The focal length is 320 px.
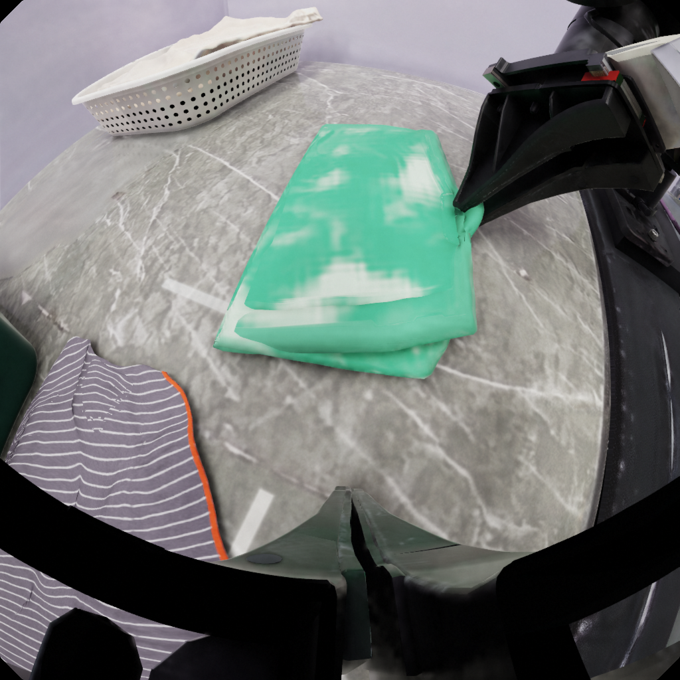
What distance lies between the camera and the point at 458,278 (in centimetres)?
16.0

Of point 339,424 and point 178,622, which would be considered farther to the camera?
point 339,424

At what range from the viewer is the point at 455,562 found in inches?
1.28

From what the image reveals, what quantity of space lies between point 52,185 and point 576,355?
56.3cm

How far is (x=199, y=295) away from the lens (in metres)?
0.175

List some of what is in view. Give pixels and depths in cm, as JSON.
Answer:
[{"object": "white plastic basket", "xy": [159, 79], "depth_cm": 20.0}]

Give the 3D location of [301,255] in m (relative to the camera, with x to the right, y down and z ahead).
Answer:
(-0.021, -0.047, 0.174)

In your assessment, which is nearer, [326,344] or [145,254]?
[326,344]

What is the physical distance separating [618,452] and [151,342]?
0.923ft

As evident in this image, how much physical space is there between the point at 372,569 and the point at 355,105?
1.397 ft

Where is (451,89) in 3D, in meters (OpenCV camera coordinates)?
(0.184, -0.413, 0.392)

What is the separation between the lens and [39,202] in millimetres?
241

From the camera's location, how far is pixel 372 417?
0.476 ft

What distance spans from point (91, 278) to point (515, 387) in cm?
28.6

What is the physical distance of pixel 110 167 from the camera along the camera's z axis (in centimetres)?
25.9

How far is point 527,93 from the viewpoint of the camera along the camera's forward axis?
116 mm

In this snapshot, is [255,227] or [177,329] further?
[255,227]

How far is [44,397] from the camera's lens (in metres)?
0.132
